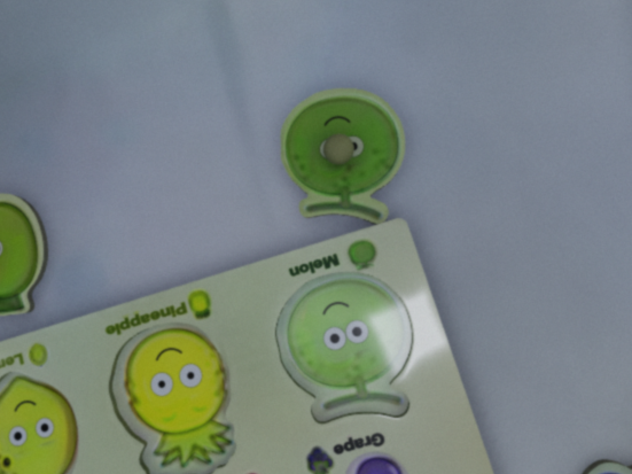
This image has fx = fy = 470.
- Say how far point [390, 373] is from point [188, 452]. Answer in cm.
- Straight line: 9.0 cm.
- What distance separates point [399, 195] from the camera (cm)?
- The camera is 20.1 cm from point [399, 195].
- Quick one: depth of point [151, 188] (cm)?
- 20.9 cm, roughly.
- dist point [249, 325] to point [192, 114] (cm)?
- Straight line: 9.8 cm.
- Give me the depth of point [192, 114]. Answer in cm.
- Point [192, 114] sits about 21.1 cm away.
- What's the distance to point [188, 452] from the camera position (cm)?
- About 19.6 cm.
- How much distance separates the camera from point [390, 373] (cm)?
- Looks like 19.2 cm.
